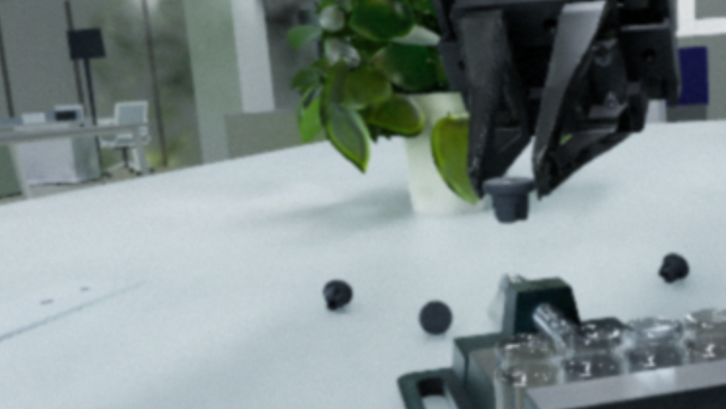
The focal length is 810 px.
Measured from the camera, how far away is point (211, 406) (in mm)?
390

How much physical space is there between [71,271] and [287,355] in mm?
368

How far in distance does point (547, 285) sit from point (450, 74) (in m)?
0.105

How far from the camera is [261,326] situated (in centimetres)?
51.5

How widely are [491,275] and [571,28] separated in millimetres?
307

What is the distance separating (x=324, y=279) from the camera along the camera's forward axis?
0.626 metres

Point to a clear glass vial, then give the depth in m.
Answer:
[647, 347], 0.250 m

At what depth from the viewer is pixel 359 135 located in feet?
2.701

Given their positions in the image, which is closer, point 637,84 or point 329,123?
point 637,84

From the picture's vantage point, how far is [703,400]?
227 mm

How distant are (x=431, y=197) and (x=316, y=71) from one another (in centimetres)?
20.7

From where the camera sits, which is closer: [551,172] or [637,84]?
[551,172]

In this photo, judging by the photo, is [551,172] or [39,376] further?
[39,376]

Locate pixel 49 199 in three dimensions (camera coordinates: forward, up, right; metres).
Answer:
(1.380, 0.007, -0.480)

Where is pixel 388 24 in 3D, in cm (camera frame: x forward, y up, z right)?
(83.5, 18.2, 2.8)

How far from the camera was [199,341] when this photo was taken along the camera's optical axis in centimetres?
49.7

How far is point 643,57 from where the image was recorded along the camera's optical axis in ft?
1.054

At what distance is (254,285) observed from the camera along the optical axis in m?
0.630
